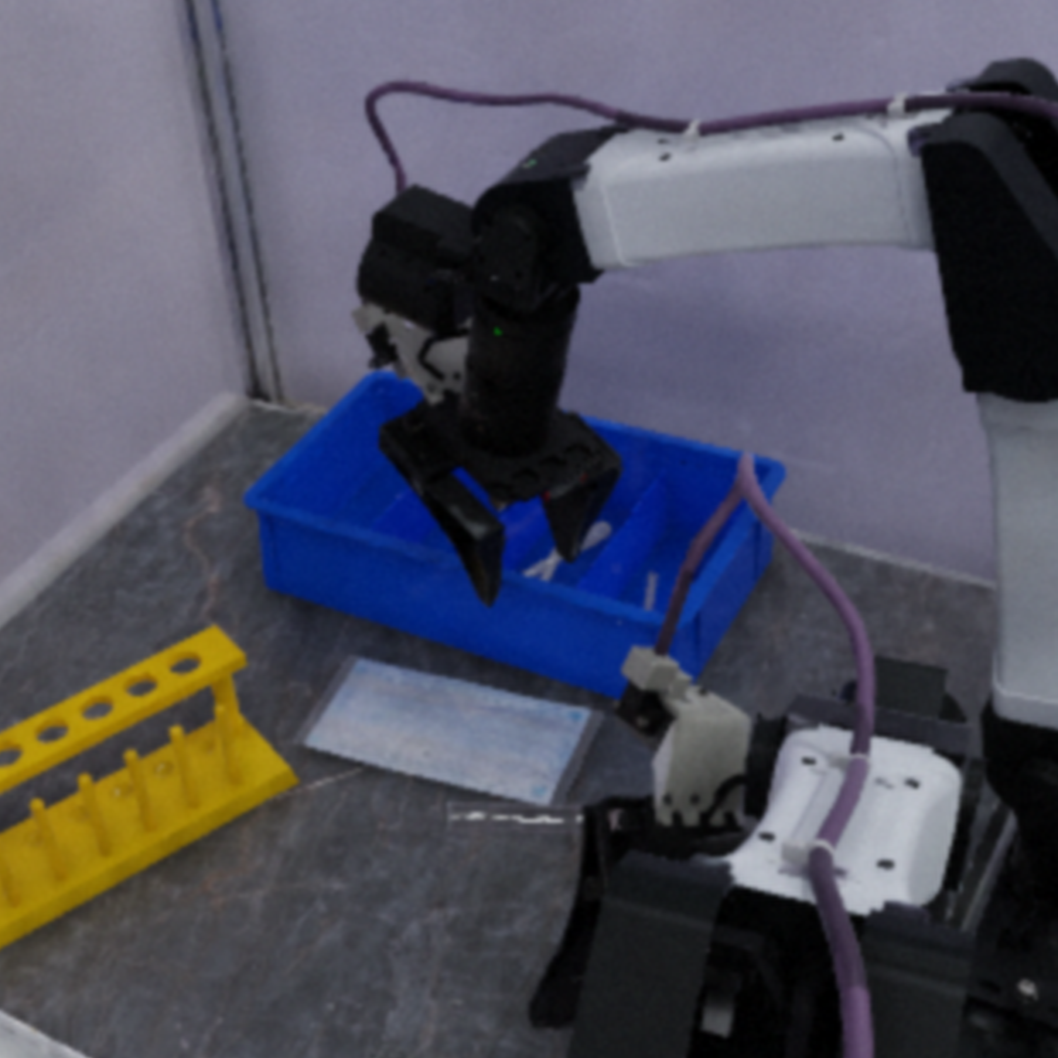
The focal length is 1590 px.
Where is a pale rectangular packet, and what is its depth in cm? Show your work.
Location: (551, 755)
Endpoints: (317, 701), (583, 760)
Size in the image = sqrt((583 - 317)**2 + (760 - 701)**2) = 272 px
Real size ~ 19.0 cm
Depth = focal length * real size / size in the image = 1590 * 19.0 / 272 = 111.1 cm
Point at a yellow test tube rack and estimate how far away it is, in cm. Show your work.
Location: (76, 858)
Endpoints: (54, 707), (137, 870)
Size in the image = sqrt((137 - 54)**2 + (870 - 707)**2) = 183 px
Real size ~ 11.6 cm
Depth = focal length * real size / size in the image = 1590 * 11.6 / 183 = 100.8 cm
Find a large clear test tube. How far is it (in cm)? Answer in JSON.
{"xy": [544, 820], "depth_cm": 99.0}
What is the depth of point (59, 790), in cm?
108.0
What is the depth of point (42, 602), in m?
1.241
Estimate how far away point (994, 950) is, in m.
0.872
